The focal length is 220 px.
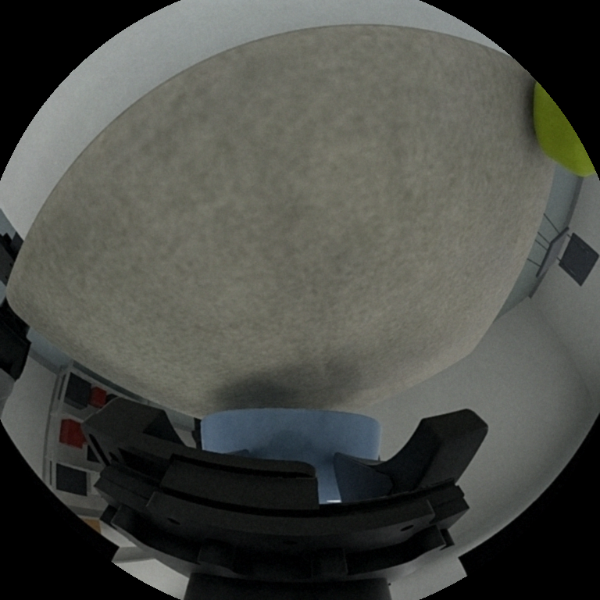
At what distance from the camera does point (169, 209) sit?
0.072 meters

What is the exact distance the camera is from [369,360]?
0.712ft

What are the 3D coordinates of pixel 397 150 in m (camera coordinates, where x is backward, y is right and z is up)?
(-0.074, 0.042, 0.064)

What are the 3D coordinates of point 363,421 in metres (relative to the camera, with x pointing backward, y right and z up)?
(-0.161, 0.053, -0.101)

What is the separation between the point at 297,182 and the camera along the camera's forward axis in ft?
0.258

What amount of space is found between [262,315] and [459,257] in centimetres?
14.7

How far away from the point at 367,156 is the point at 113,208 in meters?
0.106

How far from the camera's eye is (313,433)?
0.461ft

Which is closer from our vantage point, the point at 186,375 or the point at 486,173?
the point at 486,173

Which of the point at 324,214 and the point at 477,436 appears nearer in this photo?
the point at 477,436

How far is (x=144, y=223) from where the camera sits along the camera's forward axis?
0.072m

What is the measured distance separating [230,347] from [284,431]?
72mm

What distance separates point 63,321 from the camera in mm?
88

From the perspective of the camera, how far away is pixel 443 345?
10.31 inches

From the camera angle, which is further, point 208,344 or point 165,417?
point 208,344

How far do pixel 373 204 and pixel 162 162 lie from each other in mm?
90

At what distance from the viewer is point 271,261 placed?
0.339 feet
